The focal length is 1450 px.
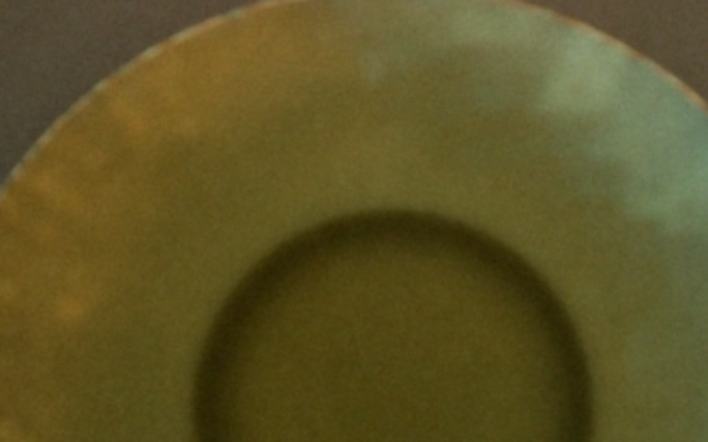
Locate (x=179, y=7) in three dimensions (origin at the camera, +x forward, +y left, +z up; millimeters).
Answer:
(202, 24, 30)

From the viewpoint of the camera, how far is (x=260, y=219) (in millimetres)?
176

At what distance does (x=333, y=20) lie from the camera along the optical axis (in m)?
0.122

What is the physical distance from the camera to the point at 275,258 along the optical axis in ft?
0.636

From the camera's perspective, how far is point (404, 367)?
19.3 centimetres

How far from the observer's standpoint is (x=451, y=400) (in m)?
0.193

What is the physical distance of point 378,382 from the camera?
193mm

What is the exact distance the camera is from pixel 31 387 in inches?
5.32

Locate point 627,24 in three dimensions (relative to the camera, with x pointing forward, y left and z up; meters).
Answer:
(0.200, -0.038, 0.027)

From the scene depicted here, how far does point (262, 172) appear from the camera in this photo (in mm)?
159

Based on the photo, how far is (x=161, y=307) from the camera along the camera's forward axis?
16.7 centimetres
